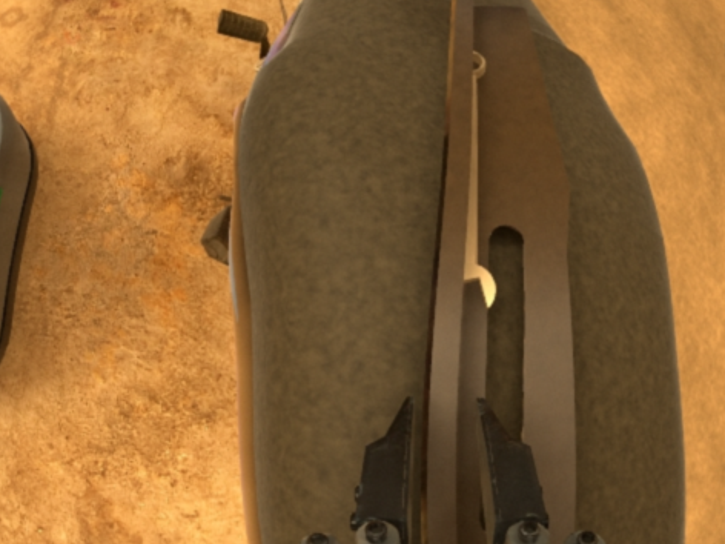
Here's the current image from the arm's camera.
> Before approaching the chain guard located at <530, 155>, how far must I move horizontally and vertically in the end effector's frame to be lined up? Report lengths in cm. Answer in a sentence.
Aligning the claw with the chain guard located at <530, 155> in gripper coordinates takes 4.3 centimeters to the right and 6.7 centimeters up.
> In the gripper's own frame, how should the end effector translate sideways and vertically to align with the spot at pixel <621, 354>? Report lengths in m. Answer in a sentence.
The sideways and vertical offset from the gripper's axis to the spot at pixel <621, 354> is 0.094 meters to the right and 0.028 meters down.
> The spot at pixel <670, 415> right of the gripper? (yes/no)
Yes.
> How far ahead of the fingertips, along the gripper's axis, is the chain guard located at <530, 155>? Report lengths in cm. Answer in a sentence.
Only counting the approach direction, the chain guard located at <530, 155> is forward of the fingertip plane by 9.8 centimeters.
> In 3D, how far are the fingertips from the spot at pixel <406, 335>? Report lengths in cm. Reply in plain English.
Straight-line range from the fingertips to the spot at pixel <406, 335>: 4.3 centimeters.
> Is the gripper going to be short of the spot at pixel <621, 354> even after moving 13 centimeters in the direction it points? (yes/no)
No.
